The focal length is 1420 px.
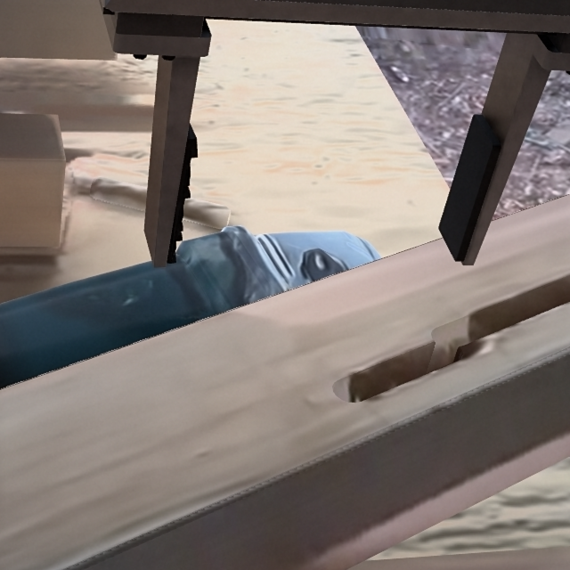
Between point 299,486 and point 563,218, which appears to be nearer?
point 299,486

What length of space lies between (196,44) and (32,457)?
0.427 feet

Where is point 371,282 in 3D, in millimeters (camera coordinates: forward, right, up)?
(517, 32, 1)

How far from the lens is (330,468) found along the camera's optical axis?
443mm

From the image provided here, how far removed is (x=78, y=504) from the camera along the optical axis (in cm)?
40.4

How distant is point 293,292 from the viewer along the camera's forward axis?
50.4 cm

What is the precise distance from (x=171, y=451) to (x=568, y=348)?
0.522ft

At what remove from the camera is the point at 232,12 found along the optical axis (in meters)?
0.379

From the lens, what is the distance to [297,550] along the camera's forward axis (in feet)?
1.509

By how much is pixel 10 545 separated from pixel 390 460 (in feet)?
0.444

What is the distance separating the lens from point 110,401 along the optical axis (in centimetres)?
44.2

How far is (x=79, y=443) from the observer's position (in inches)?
16.69

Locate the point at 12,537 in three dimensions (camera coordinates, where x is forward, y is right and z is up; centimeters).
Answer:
(39.0, -7.5, -7.0)

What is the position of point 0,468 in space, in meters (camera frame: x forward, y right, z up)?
(0.410, -0.083, -0.053)

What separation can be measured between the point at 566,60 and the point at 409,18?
2.21 inches

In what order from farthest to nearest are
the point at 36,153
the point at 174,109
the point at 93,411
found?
the point at 36,153 > the point at 93,411 > the point at 174,109

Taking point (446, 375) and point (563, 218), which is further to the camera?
point (563, 218)

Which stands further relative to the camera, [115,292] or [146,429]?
[115,292]

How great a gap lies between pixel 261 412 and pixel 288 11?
133 mm

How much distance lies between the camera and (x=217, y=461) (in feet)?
1.405

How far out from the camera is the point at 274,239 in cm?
61.1

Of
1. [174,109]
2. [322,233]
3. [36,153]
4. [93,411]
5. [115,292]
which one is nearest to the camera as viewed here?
[174,109]

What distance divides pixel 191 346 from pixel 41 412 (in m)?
0.061
